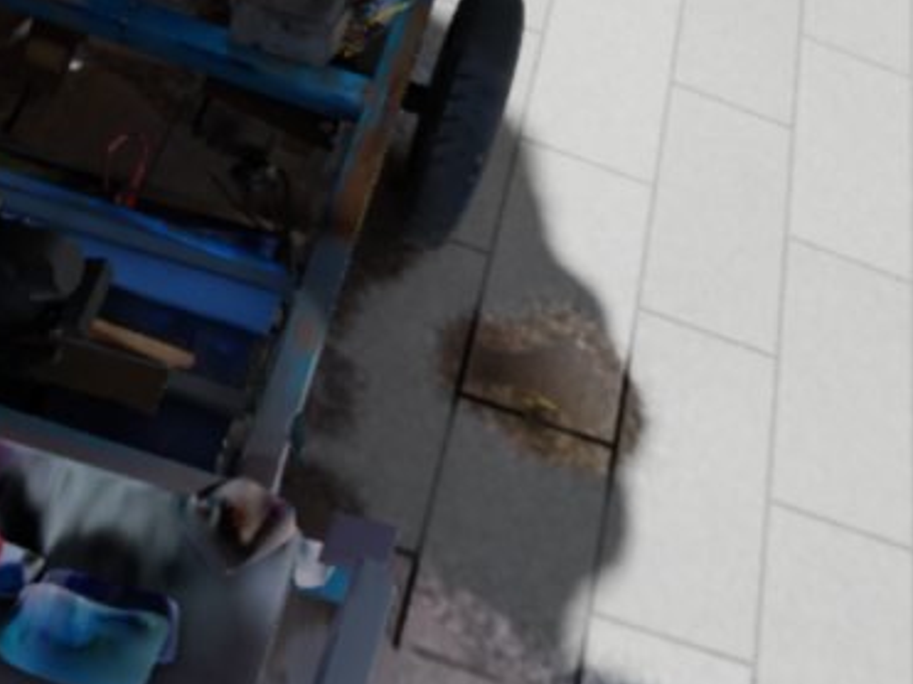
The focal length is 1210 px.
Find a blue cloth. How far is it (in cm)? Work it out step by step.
Location: (57, 636)
Endpoints: (7, 615), (154, 664)
Size in pixels = √((154 - 7)² + (664 - 615)²) = 155 px
Actual size ≈ 14.0 cm
Distance = focal length · actual size / size in pixels = 1210 · 14.0 / 155 = 109.3 cm
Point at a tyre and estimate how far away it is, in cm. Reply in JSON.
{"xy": [468, 79], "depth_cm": 186.9}
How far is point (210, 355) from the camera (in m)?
1.571
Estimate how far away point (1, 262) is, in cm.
121.1
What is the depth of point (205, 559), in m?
1.188
